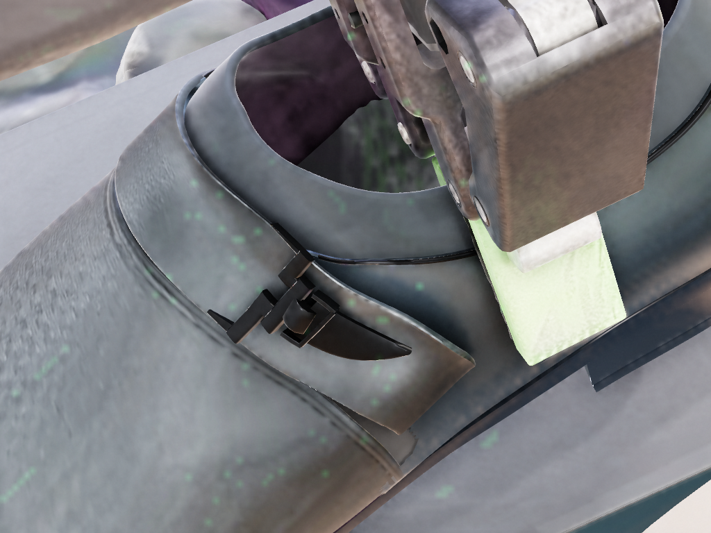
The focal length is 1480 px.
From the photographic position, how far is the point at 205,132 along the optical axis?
293mm

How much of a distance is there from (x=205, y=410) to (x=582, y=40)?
136 mm

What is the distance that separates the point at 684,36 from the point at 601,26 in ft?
0.296

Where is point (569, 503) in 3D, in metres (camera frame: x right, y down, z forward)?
(0.052, 0.058, 0.360)

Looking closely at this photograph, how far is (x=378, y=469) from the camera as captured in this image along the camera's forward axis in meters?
0.318

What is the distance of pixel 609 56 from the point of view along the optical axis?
20.3 centimetres

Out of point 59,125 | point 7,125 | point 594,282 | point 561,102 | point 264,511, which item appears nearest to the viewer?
point 561,102

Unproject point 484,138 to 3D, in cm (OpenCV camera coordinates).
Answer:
(1.9, -1.9, 21.8)

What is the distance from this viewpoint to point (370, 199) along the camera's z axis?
0.282 meters

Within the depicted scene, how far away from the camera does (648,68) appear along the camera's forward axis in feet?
0.693

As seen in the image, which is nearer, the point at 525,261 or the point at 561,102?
the point at 561,102

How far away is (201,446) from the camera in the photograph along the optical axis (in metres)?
0.307

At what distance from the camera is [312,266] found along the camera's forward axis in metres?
0.287

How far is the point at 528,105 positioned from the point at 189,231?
0.109 m

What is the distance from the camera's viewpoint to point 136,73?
849 millimetres

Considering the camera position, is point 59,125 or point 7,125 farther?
point 7,125

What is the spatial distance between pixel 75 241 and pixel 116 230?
16mm

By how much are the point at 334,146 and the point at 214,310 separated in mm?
67

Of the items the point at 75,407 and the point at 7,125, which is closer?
the point at 75,407

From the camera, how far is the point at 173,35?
2.828 feet

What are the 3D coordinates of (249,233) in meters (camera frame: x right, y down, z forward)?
(-0.021, -0.006, 0.290)

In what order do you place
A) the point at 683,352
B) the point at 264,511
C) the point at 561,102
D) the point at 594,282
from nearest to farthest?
the point at 561,102 < the point at 594,282 < the point at 264,511 < the point at 683,352

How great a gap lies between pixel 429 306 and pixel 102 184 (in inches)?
3.14
